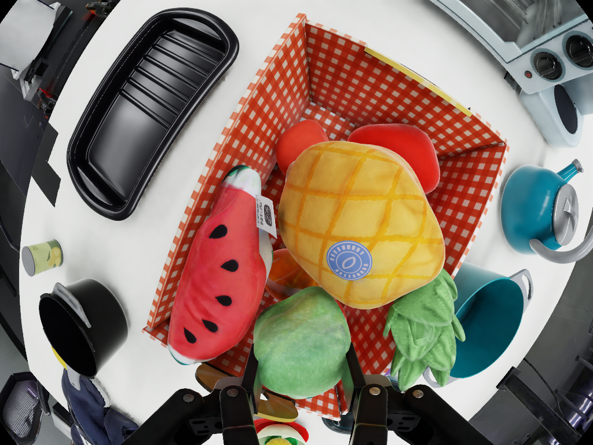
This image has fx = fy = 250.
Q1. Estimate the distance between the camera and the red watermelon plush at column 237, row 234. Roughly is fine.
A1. Along the camera's viewing axis, the red watermelon plush at column 237, row 234 is 5 inches out.

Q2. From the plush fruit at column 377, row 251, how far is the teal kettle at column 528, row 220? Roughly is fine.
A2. The segment joining the plush fruit at column 377, row 251 and the teal kettle at column 528, row 220 has a length of 10 inches.

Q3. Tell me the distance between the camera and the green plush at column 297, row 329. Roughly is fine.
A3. From the viewpoint of this photo, the green plush at column 297, row 329 is 5 inches away.

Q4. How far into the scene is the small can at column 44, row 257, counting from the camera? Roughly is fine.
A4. The picture puts the small can at column 44, row 257 at a depth of 8 inches.

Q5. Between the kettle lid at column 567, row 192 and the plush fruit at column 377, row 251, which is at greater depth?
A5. Of the kettle lid at column 567, row 192 and the plush fruit at column 377, row 251, the more distant from the viewpoint is the kettle lid.

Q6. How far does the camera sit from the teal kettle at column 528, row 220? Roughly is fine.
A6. Seen from the camera, the teal kettle at column 528, row 220 lies at a depth of 7 inches.

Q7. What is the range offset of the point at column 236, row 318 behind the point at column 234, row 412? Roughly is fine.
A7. The point at column 236, row 318 is more remote from the camera than the point at column 234, row 412 by 3 inches.

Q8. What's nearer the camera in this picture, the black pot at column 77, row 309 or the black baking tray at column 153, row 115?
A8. Between the black pot at column 77, row 309 and the black baking tray at column 153, row 115, the lens is nearest to the black pot.

